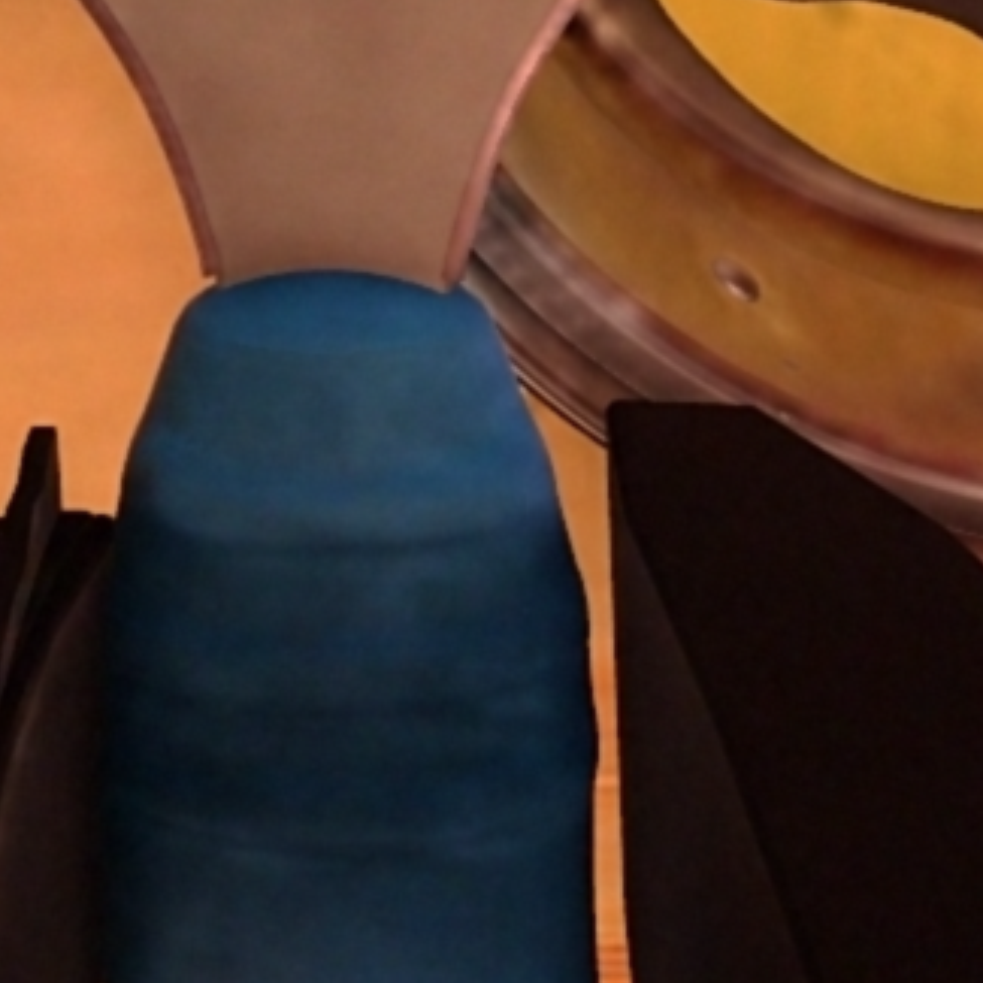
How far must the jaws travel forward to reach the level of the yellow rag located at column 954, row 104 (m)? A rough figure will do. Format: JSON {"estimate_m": 0.05}
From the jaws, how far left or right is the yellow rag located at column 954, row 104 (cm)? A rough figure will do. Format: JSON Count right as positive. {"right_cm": 4}
